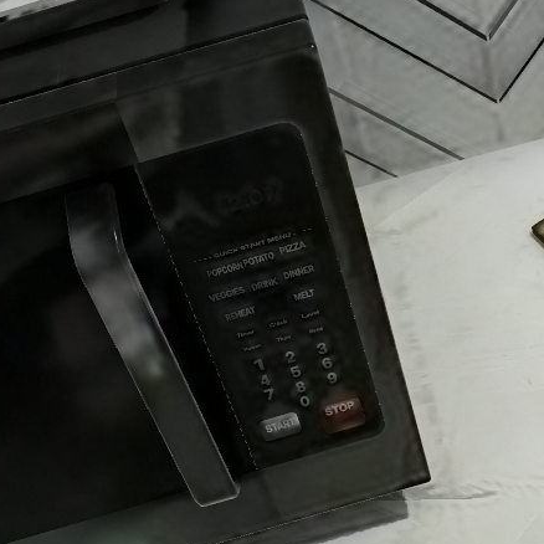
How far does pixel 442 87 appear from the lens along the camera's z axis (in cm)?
104.9

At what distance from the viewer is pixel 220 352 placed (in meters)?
0.661

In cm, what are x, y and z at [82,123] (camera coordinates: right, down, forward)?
(-8.7, -6.8, 58.2)

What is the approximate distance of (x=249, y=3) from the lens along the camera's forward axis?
2.064ft

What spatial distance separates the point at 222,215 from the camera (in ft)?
2.017

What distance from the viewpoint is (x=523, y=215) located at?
3.256 feet

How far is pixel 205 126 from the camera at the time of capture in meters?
0.588

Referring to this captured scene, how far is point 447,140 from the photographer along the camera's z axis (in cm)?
107.8

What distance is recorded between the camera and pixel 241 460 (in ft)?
2.319

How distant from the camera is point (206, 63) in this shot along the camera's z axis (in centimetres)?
58.4

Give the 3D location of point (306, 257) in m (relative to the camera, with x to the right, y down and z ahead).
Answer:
(0.018, -0.007, 0.633)

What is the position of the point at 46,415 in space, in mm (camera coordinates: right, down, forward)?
(-125, 80, 674)

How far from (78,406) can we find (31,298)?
0.075 m
